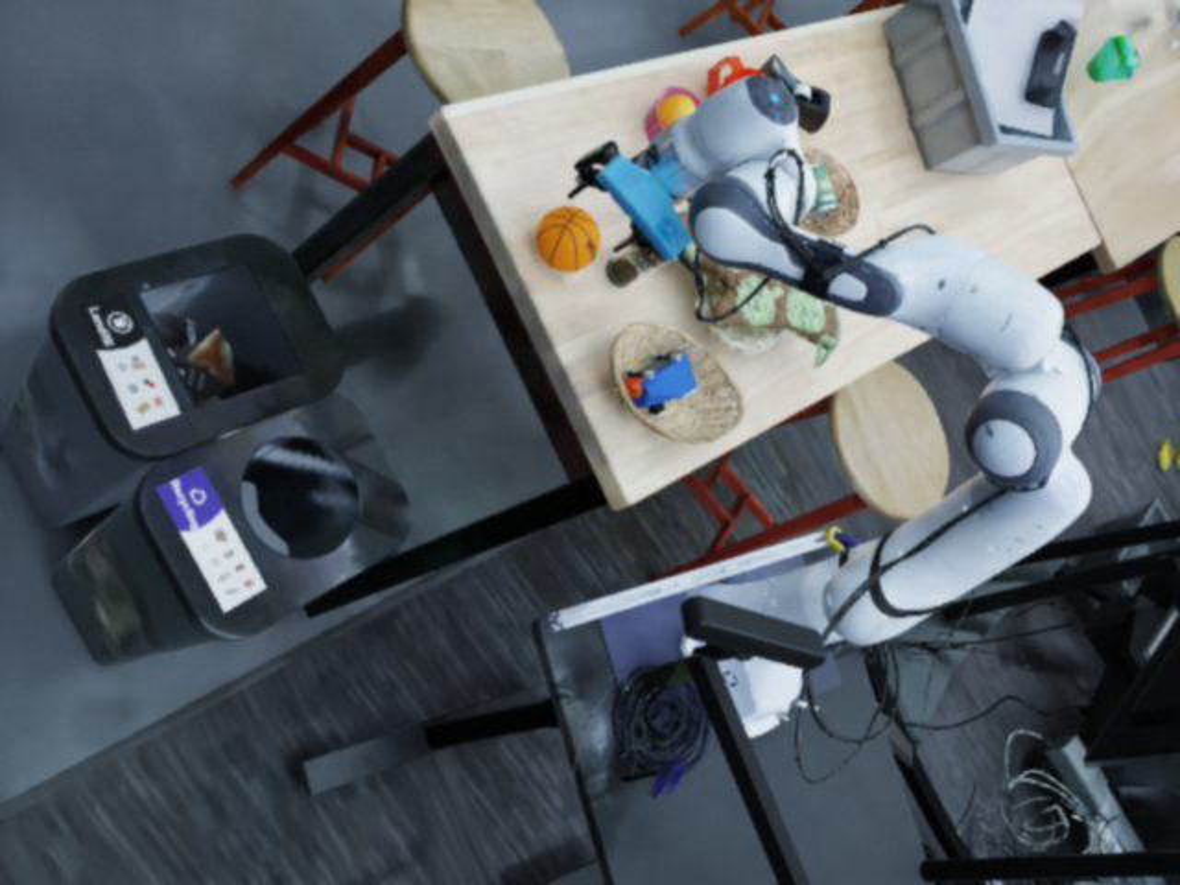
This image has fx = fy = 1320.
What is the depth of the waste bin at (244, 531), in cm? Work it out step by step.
Physical size ≈ 28.0 cm
Opposite edges: (181, 451), (274, 622)
Apparent size = √((274 − 181)² + (622 − 451)²) = 195 px
Distance from the camera = focal length × physical size ÷ apparent size = 1320 × 28.0 ÷ 195 = 189.5 cm
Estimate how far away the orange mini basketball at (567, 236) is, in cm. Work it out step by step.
Physical size ≈ 8.7 cm
Opposite edges: (567, 206), (567, 272)
Apparent size = 272 − 206 = 66 px
Distance from the camera = focal length × physical size ÷ apparent size = 1320 × 8.7 ÷ 66 = 174.0 cm
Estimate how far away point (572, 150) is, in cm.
190.7
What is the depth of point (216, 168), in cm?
270.0
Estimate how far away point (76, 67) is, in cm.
257.0
